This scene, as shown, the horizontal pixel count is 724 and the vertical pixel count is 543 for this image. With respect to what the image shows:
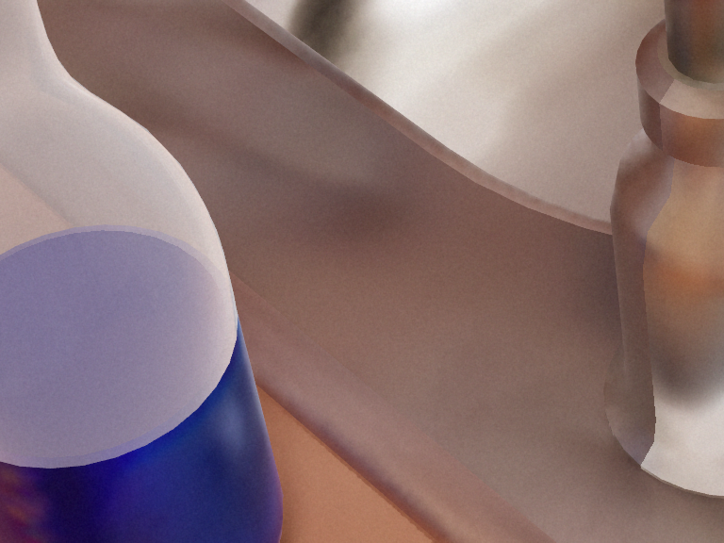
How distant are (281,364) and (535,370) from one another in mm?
54

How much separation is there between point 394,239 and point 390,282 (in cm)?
1.3

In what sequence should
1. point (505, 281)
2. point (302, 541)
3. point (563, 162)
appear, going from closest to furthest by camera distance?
point (302, 541)
point (505, 281)
point (563, 162)

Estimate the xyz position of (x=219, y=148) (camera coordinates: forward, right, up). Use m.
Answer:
(0.604, -0.033, 0.028)

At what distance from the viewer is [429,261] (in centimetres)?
57.1

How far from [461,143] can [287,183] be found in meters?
0.225

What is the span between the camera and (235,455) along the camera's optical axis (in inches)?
19.34

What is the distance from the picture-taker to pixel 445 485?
1.731 feet

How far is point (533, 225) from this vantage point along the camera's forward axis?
1.884 feet

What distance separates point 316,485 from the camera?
1.762 feet

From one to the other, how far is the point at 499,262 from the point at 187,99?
0.094 metres

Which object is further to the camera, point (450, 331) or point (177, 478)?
point (450, 331)

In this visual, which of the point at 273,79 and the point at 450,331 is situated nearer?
the point at 450,331

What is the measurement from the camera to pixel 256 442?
1.645 ft

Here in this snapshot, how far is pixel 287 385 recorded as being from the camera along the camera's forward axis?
0.552 metres

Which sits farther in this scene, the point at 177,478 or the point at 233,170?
the point at 233,170

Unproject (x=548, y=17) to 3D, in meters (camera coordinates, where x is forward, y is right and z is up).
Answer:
(0.844, 0.059, 0.081)

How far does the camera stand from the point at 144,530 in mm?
485

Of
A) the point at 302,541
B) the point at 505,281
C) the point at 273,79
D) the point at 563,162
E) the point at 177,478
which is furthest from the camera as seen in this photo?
the point at 563,162

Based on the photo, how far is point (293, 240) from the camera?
58.1 centimetres

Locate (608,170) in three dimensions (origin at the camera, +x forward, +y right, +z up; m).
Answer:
(0.802, 0.075, 0.031)

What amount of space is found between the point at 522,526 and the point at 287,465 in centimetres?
5.3

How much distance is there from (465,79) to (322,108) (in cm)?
22.6
